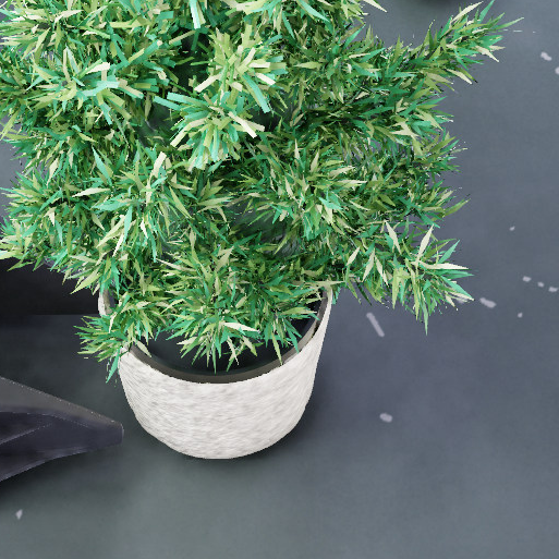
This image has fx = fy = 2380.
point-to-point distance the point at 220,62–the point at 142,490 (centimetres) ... 26.9
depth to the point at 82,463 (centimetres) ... 96.3
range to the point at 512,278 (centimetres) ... 101.3
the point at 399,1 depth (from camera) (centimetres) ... 110.0
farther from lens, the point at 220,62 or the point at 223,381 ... point at 223,381
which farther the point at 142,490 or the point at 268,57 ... point at 142,490
